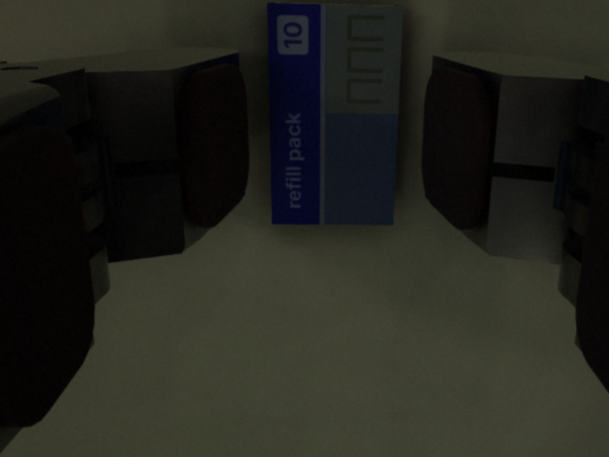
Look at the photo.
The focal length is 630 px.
<question>Estimate the distance between the camera and the blue staple box at (317, 138). Give it in centimetres. Return JSON.</question>
<answer>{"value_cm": 15.8}</answer>
<question>camera to the spot at pixel (534, 287) distance pls
Give it in centimetres. Return JSON.</question>
<answer>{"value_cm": 18.6}</answer>
<question>Estimate depth: the spot at pixel (287, 177). Give it in centimetres. Return JSON.</question>
<answer>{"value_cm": 16.2}</answer>
<question>is the spot at pixel (32, 196) closer than 8.4cm to the camera
Return JSON.</question>
<answer>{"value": true}</answer>
<question>Where along the depth axis is the spot at pixel (389, 220), counting from the camera? Give it in centimetres. Return JSON.</question>
<answer>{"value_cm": 16.5}</answer>
